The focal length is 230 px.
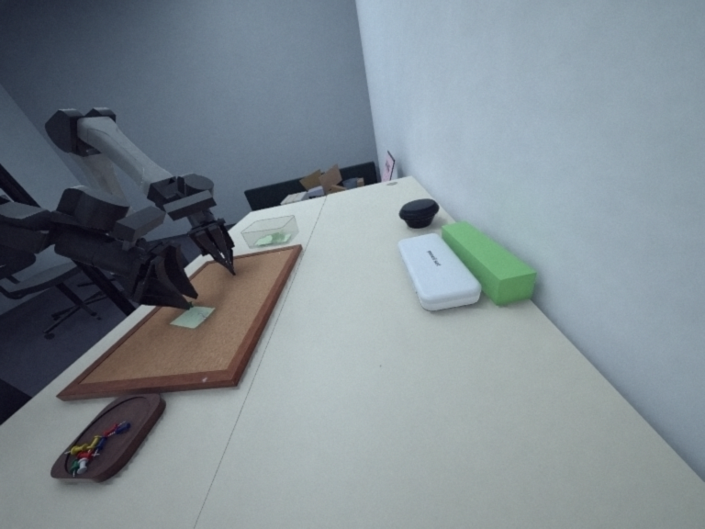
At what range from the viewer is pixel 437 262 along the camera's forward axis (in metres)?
0.404

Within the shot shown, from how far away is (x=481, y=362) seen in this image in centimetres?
27.1

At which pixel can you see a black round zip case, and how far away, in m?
[417, 215], 0.558 m

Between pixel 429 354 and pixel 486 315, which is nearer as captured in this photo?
pixel 429 354

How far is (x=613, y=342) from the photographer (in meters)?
0.230

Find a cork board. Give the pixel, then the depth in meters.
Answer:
[168, 354], 0.381 meters

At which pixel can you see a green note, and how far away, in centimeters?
(188,320), 44.7 centimeters

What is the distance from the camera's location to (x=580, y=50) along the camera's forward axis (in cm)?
21.2

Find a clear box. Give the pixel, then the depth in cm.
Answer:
(255, 235), 70.0 cm

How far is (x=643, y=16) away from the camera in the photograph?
0.164 metres

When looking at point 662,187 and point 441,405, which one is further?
point 441,405

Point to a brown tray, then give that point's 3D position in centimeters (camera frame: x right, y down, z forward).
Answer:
(140, 422), at (-26.4, 19.7, 28.9)

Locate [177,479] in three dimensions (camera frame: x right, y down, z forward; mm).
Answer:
(-179, 221, 237)

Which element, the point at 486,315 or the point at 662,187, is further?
the point at 486,315

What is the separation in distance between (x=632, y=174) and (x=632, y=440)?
8.54 inches

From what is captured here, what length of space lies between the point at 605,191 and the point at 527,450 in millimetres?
241

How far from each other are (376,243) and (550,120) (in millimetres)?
374

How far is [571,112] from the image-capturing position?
0.759ft

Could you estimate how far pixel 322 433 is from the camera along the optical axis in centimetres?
24.5

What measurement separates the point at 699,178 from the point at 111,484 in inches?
22.49

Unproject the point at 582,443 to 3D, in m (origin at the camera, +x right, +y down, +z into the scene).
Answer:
(0.193, 0.150, 0.195)

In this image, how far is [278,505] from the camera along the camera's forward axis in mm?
204

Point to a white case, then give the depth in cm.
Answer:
[447,276], 36.5 cm
